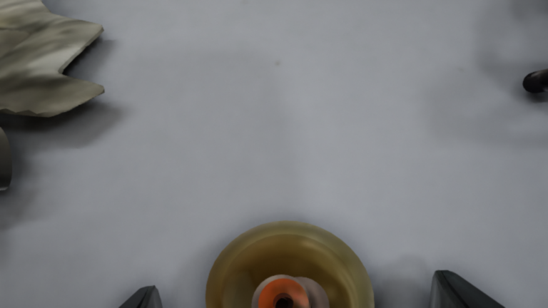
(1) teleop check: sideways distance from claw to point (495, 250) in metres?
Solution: 0.046 meters to the right
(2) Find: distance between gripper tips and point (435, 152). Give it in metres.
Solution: 0.054 meters
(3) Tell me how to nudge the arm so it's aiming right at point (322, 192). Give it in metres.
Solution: 0.008 meters to the right / 0.010 meters up
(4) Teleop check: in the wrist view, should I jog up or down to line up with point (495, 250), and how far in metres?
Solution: 0.003 meters up
